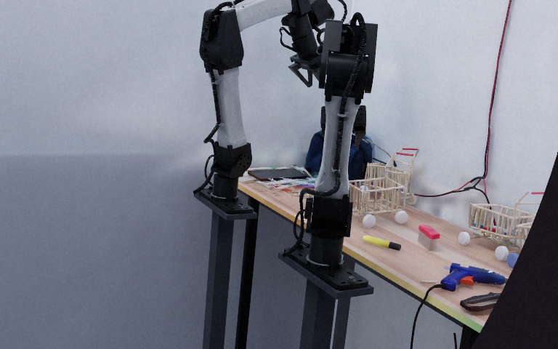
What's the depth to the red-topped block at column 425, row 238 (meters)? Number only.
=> 1.42
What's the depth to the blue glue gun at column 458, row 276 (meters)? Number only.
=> 1.20
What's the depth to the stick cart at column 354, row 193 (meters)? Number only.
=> 1.56
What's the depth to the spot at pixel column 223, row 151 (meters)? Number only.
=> 1.57
